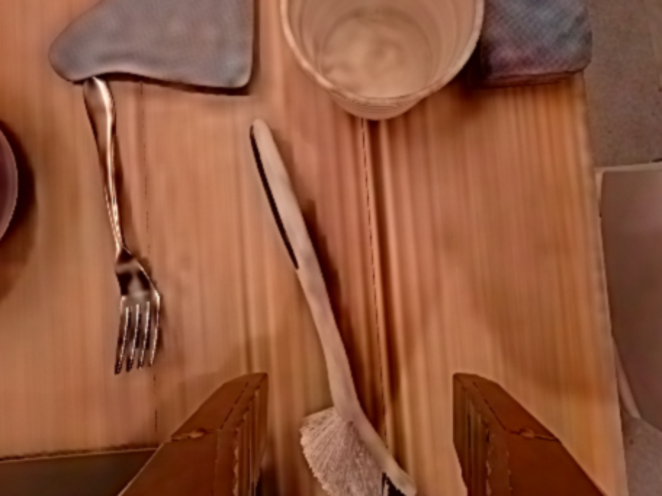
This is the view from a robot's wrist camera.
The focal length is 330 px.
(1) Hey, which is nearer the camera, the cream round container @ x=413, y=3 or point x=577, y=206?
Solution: The cream round container @ x=413, y=3 is in front.
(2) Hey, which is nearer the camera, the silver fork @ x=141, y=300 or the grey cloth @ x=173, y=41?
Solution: The grey cloth is in front.
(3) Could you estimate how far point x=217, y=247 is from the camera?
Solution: 23.4 cm.
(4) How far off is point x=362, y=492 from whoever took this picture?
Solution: 19.0 cm.
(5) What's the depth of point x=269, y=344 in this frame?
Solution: It's roughly 24.1 cm from the lens.
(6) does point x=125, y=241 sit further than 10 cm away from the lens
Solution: yep
